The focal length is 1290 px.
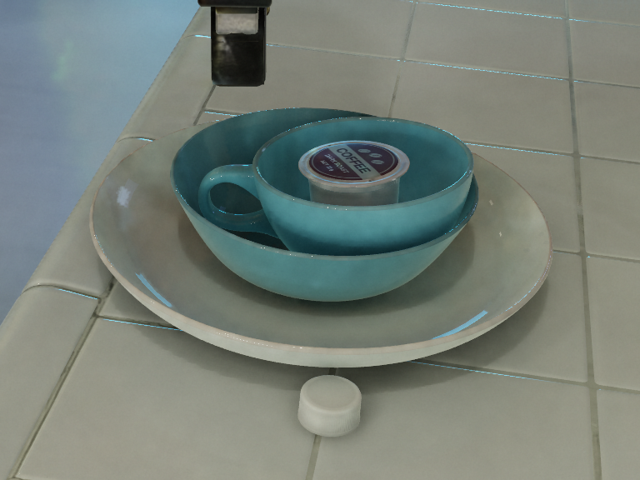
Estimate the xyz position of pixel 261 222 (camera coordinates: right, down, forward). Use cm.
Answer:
(-2.8, -0.8, 60.5)

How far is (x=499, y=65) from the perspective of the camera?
86.3 centimetres

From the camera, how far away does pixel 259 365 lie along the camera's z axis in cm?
56.2

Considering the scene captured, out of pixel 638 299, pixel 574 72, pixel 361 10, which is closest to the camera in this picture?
pixel 638 299

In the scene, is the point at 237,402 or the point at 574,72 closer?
the point at 237,402

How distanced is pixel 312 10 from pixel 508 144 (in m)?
0.227

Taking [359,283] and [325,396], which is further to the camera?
[359,283]

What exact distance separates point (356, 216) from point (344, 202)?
27 millimetres

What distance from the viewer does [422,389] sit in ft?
1.823

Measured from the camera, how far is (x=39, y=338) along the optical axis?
1.850ft

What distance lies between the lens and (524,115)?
2.620ft

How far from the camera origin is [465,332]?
537 millimetres

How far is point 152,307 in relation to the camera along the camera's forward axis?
0.542 m

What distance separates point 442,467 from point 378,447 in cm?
2.7

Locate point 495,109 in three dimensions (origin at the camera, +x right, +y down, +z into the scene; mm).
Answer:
(109, -81, 803)

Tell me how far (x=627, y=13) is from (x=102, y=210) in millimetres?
507

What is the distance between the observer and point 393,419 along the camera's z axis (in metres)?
0.537
